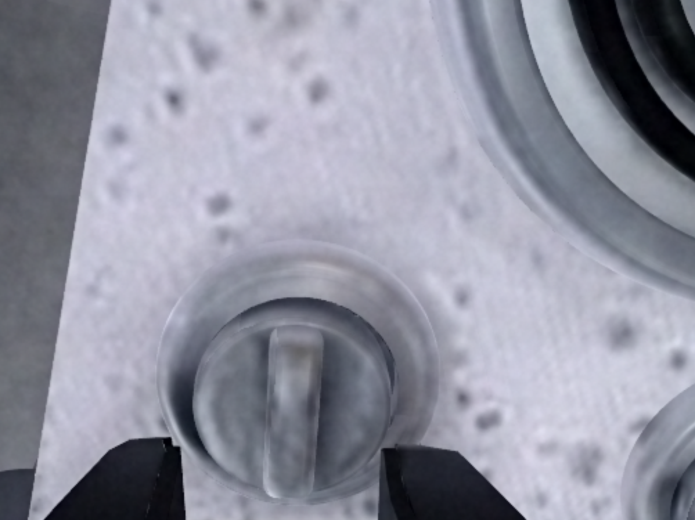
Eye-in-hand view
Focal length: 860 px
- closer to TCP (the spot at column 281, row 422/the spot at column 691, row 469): spot at column 281, row 422
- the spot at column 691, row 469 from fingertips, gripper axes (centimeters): 7.7 to the right / 1.1 down / 2.6 forward
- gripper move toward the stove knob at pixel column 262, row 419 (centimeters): 0.4 to the left / 0.1 up / 2.2 forward
